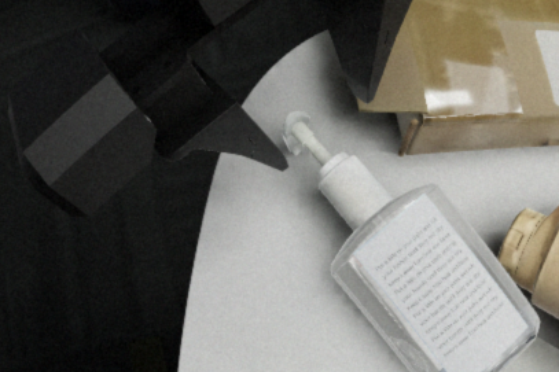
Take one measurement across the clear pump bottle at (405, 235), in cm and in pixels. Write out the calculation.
Real size ≈ 7.2 cm
Edges: (342, 287), (450, 199)
Apparent size = √((450 - 342)² + (287 - 199)²) = 139 px
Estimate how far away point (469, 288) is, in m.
0.22
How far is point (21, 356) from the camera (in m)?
1.02
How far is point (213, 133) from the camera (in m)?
0.15
